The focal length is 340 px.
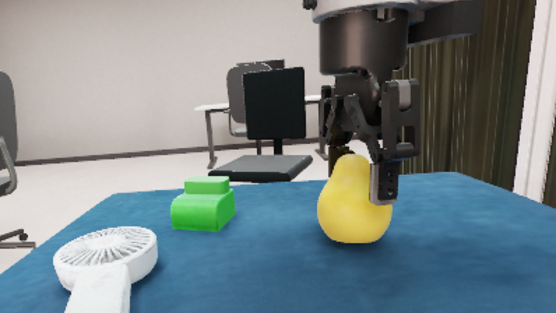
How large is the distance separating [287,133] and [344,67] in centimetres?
185.9

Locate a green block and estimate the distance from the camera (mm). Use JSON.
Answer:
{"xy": [197, 213], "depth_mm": 396}

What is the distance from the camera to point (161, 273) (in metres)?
0.303

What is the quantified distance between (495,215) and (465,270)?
14.6 centimetres

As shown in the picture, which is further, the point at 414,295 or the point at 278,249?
the point at 278,249

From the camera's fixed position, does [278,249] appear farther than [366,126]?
Yes

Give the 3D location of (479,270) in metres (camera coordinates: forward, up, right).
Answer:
(0.302, -0.095, 0.163)

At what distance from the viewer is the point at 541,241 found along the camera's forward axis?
352mm

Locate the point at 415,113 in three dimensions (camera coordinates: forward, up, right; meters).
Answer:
(0.278, 0.031, 0.101)

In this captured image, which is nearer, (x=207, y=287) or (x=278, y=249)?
(x=207, y=287)

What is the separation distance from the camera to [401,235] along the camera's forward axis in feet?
1.221

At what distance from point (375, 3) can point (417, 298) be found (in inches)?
8.89

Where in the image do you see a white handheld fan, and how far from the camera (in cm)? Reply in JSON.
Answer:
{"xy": [97, 274], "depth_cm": 25.1}

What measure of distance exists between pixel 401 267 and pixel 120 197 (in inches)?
17.74

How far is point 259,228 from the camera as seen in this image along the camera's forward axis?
402 millimetres

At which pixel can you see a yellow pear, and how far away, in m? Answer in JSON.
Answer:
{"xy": [344, 208], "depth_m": 0.328}

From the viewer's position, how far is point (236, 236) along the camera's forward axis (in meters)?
0.380

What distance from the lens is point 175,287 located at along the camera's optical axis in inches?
11.01

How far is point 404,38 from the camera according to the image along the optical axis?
30.9 cm

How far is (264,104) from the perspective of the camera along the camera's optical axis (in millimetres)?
2173
